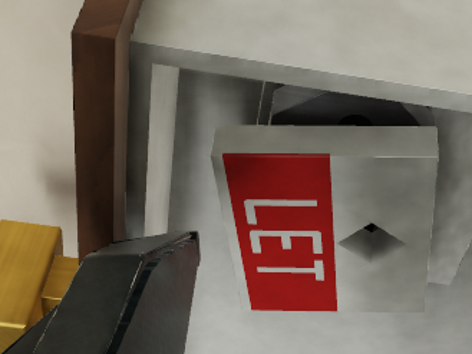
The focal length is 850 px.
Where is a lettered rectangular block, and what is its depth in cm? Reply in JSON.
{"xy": [279, 262], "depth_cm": 15.4}
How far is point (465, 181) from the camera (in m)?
0.158
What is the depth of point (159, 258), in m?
0.105
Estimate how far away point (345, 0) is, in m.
0.120
